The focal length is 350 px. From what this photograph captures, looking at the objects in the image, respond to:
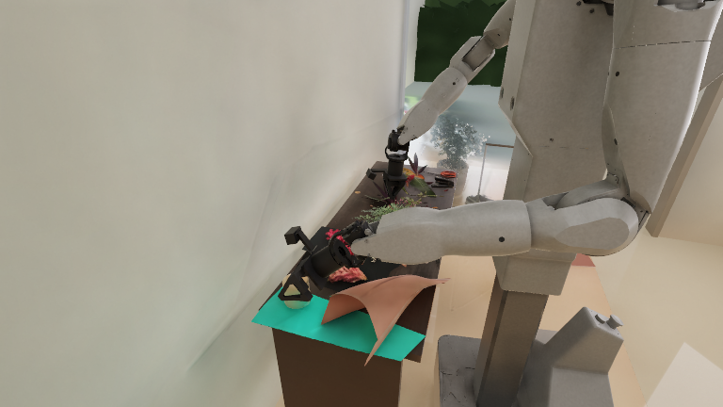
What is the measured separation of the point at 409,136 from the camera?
119.5 cm

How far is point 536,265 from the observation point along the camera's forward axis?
91.4 centimetres

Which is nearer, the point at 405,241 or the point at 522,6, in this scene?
the point at 405,241

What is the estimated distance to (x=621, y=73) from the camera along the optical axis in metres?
0.53

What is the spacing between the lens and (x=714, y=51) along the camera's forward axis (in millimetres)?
639

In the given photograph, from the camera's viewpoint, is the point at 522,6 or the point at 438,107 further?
the point at 438,107

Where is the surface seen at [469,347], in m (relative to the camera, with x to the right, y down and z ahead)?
(0.447, 0.595, 1.462)

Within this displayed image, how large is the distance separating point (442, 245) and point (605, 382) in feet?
2.86

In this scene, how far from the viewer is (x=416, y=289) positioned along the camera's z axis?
3.137ft

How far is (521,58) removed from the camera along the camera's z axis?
72.2cm

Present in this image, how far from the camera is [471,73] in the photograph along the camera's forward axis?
1231mm

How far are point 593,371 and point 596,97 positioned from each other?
87.2 cm

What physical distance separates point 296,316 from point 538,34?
34.62 inches

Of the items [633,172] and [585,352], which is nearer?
[633,172]

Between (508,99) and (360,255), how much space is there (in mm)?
485

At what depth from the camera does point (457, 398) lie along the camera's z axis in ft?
4.16

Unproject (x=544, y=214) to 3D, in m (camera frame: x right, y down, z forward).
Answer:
(0.319, 0.019, 0.614)
